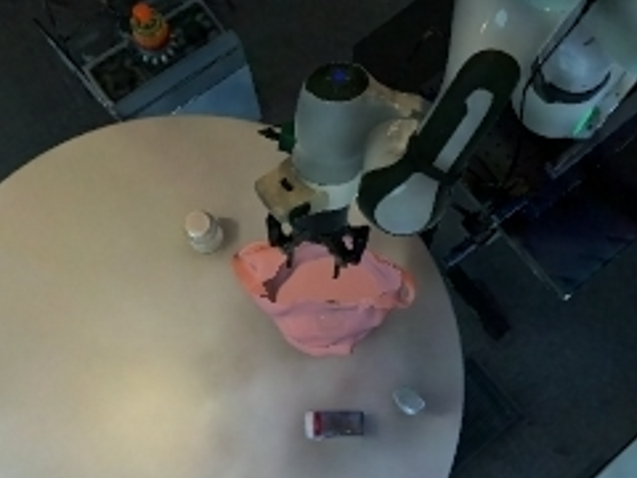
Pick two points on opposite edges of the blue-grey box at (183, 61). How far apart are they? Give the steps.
Actual size ≈ 42.1 cm
Opposite edges: (85, 83), (243, 49)
Size in the image = √((243 − 85)² + (83 − 49)²) = 162 px
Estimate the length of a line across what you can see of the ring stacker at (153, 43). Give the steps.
Actual size ≈ 13.6 cm
Opposite edges: (153, 11), (153, 63)
Size in the image = 63 − 11 = 52 px
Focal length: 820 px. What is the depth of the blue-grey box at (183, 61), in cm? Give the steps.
Distance = focal length × actual size ÷ size in the image = 820 × 42.1 ÷ 162 = 213.1 cm
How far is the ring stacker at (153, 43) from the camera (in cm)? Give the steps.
Distance = focal length × actual size ÷ size in the image = 820 × 13.6 ÷ 52 = 214.5 cm
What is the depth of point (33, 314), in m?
1.335
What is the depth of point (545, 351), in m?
2.450
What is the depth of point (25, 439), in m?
1.304
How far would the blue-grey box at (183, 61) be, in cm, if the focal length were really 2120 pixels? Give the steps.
Distance = focal length × actual size ÷ size in the image = 2120 × 42.1 ÷ 162 = 550.9 cm
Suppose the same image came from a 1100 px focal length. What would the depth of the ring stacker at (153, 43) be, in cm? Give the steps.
Distance = focal length × actual size ÷ size in the image = 1100 × 13.6 ÷ 52 = 287.7 cm
